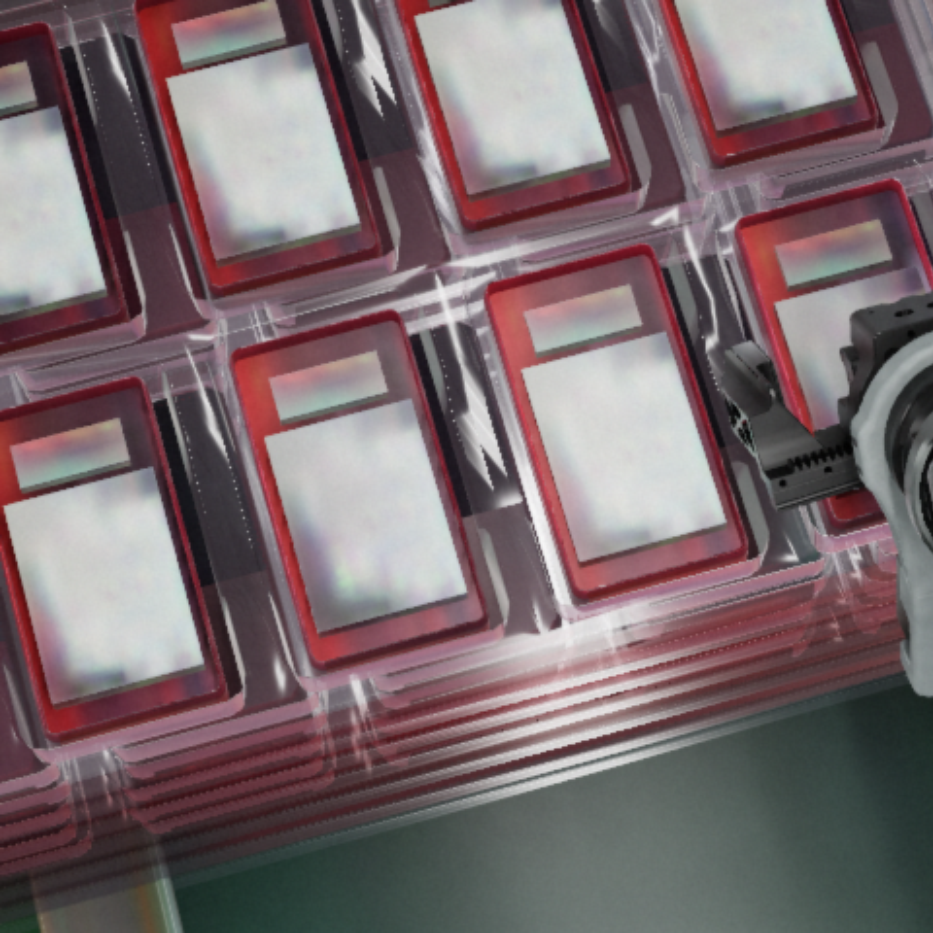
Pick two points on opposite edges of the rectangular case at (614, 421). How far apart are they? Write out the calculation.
Actual size ≈ 6.0 cm
Edges: (524, 449), (701, 396)
Size in the image = √((701 - 524)² + (449 - 396)²) = 185 px
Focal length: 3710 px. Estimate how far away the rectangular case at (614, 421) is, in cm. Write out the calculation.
Depth = focal length · actual size / size in the image = 3710 · 6.0 / 185 = 120.3 cm
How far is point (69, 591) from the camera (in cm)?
117.7
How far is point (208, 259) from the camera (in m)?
1.226
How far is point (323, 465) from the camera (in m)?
1.194
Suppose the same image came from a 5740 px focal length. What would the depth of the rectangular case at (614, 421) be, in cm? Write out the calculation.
Depth = focal length · actual size / size in the image = 5740 · 6.0 / 185 = 186.2 cm
